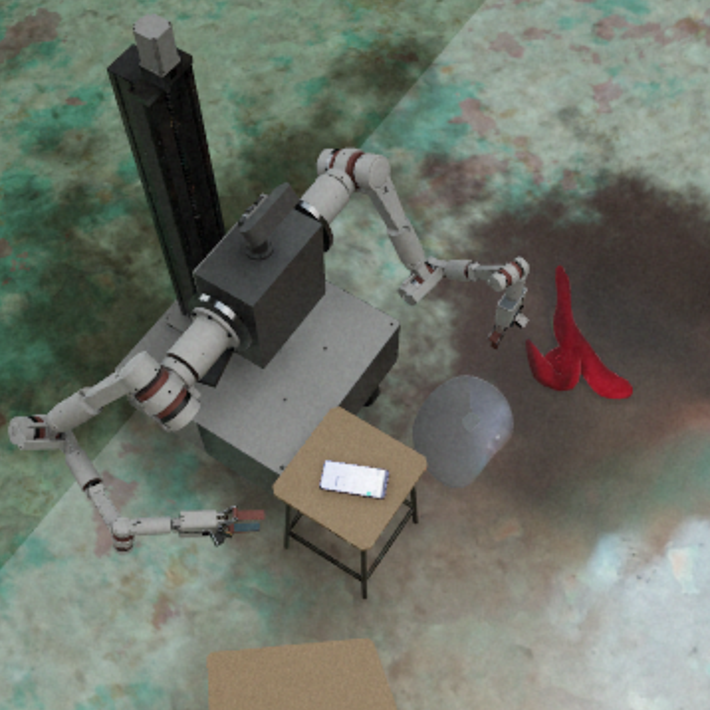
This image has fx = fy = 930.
Judging by eye, the low stool at (352, 433) is 2.35 m from the camera.
The pale grey rounded blob at (467, 423) appears at a camera distance of 2.71 m.
When pixel (332, 112) and pixel (205, 512) are compared by camera distance, the farther is pixel (332, 112).
Pixel (213, 94) appears at a camera distance of 3.54 m.
Of pixel (443, 419) and pixel (78, 227), the lower depth value goes to pixel (443, 419).
